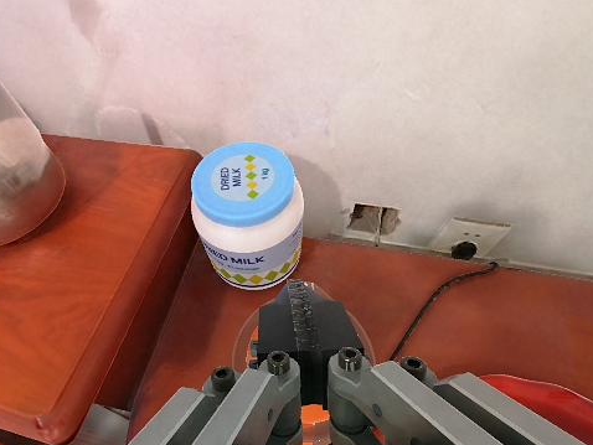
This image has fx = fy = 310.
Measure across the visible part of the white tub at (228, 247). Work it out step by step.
Real size ≈ 12.5 cm
Edges: (203, 246), (302, 229)
Size in the image = √((302 - 203)² + (246 - 229)²) = 100 px
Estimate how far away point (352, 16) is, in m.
0.298
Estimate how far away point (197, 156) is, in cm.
40.3
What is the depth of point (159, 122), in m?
0.466
